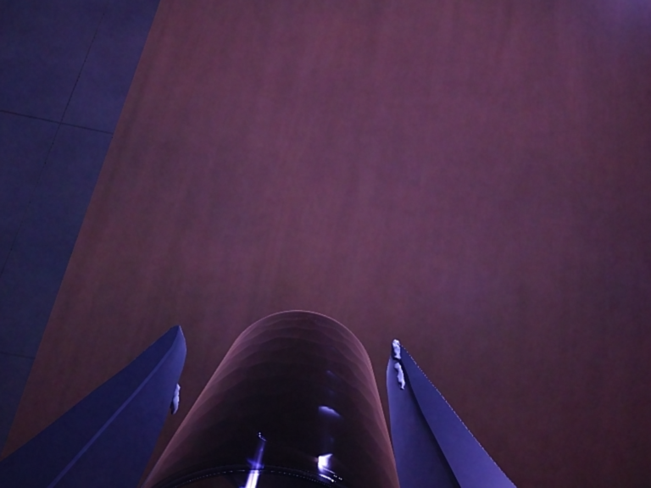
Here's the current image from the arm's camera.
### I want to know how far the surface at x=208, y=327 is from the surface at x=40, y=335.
Just about 93.2 centimeters.

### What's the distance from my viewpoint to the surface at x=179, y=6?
I'd estimate 23.9 centimeters.

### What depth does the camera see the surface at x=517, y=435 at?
Close to 19.8 centimeters.

